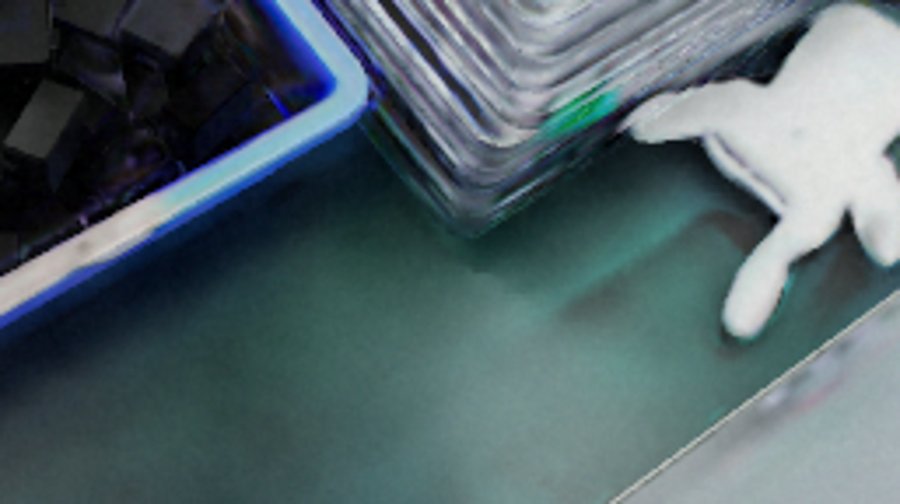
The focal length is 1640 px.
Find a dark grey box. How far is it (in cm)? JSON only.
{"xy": [54, 124], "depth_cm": 73.0}
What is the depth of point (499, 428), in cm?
81.1
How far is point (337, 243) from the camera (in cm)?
83.8
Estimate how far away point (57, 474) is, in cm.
75.3
